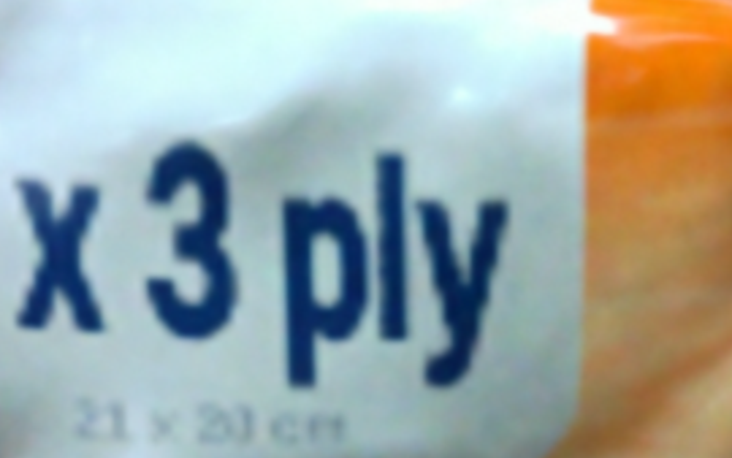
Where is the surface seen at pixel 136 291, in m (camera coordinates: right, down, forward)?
(-0.010, 0.003, 0.070)

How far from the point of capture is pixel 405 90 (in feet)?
0.225

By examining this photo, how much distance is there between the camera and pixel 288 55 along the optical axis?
69 mm

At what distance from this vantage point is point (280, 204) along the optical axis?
0.228ft

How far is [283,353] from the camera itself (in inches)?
2.75

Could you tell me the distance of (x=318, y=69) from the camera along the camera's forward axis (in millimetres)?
69

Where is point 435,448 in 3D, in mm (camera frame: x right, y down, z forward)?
(3, 10, 71)

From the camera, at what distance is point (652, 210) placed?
67 mm

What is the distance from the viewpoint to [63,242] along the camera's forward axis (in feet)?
0.228

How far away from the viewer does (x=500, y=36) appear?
0.224 feet

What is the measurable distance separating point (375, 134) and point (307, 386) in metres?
0.011

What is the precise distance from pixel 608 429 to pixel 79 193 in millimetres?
26

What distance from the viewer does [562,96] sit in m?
0.068

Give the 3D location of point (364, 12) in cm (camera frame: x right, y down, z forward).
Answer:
(0.0, -0.9, 6.9)
